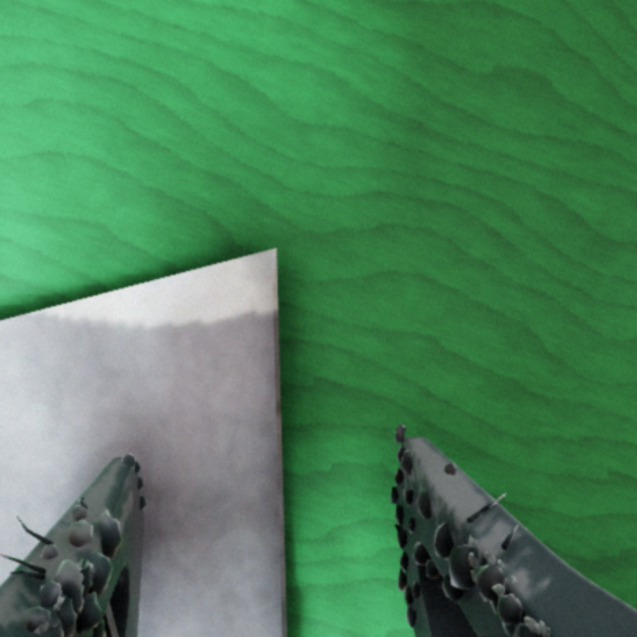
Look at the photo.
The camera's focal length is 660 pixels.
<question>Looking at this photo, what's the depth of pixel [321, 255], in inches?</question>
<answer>approximately 4.8 inches</answer>
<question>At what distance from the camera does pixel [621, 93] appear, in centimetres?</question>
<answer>approximately 13.5 centimetres</answer>
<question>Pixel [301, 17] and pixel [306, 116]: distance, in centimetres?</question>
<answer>approximately 1.7 centimetres</answer>
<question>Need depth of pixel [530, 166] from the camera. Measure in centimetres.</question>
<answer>approximately 13.1 centimetres</answer>
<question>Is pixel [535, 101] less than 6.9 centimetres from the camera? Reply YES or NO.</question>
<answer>NO</answer>
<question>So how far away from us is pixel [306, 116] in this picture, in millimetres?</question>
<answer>approximately 120 millimetres</answer>
